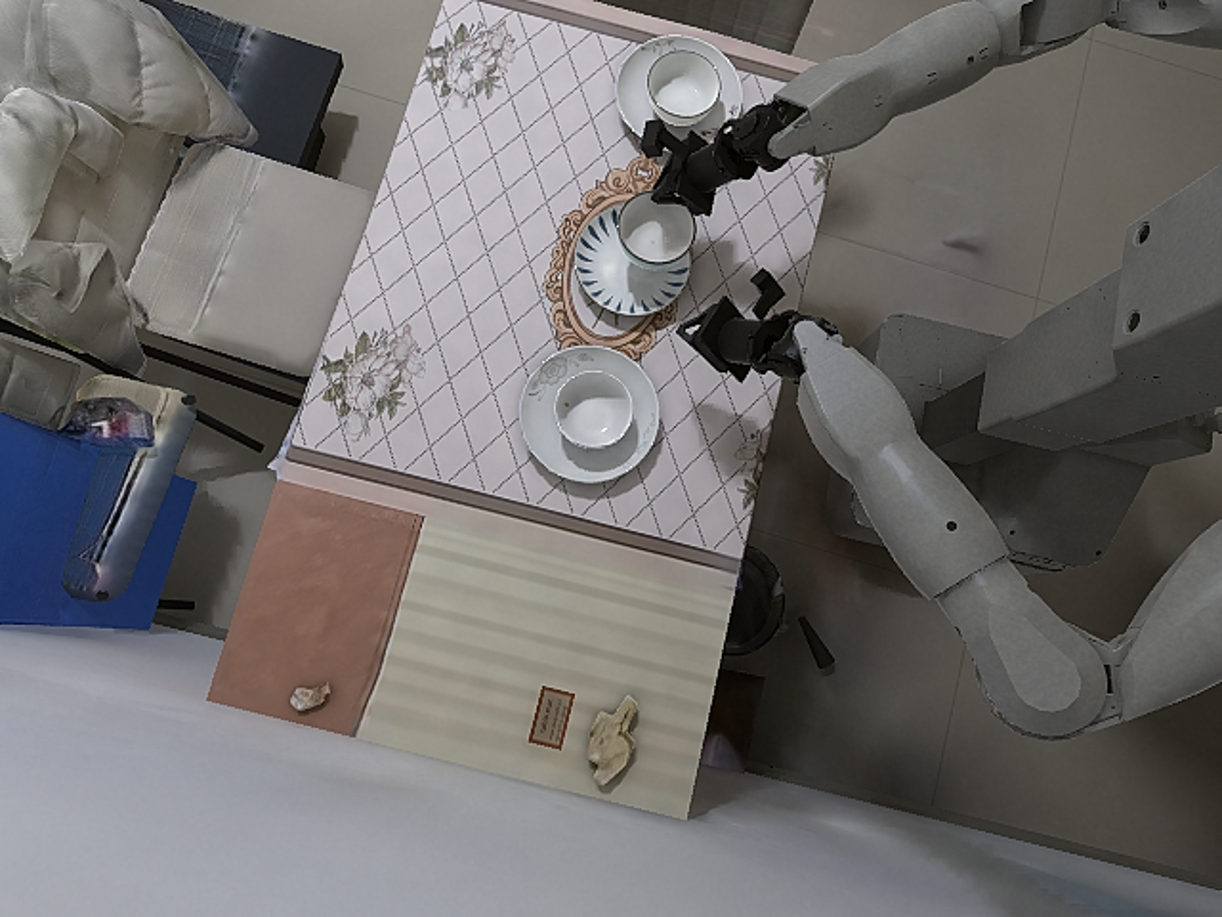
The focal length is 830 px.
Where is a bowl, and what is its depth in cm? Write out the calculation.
Position in the image: (640, 243)
Edge pixels: (619, 214), (691, 250)
Apparent span = √((691 − 619)² + (250 − 214)²) = 80 px
True span ≈ 11.8 cm
Depth = focal length × true span ÷ apparent span = 830 × 11.8 ÷ 80 = 122.4 cm
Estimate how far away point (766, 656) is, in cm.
195.7
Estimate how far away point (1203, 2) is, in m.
0.95
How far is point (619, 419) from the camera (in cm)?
124.8
